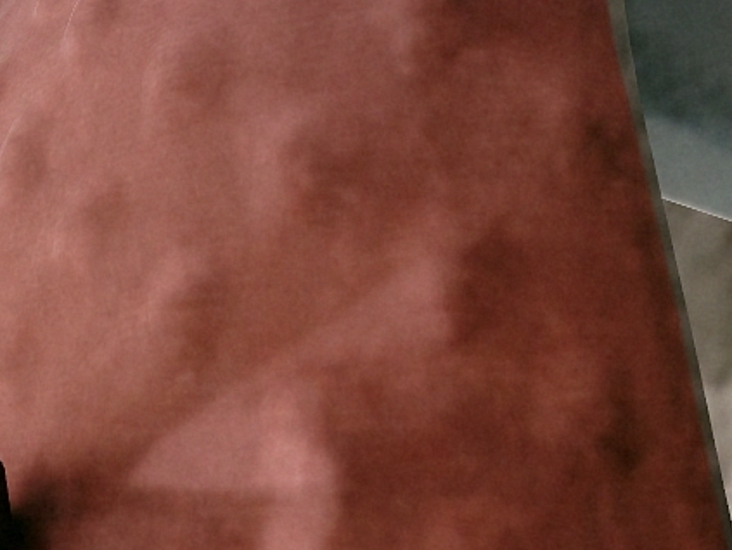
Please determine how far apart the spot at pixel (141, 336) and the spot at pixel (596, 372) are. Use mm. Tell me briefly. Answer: They're about 45 millimetres apart.
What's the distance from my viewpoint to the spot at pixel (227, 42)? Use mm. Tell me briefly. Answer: Close to 102 millimetres.
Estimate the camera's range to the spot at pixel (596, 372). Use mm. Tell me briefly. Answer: Roughly 85 millimetres.
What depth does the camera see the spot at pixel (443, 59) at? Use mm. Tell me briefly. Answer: That's 94 millimetres.
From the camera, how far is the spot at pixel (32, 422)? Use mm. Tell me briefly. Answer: Somewhere near 105 millimetres.
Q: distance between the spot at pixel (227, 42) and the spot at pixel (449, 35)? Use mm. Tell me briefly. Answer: I'd say 24 millimetres.
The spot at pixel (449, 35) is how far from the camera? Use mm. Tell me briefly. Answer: Close to 94 millimetres.
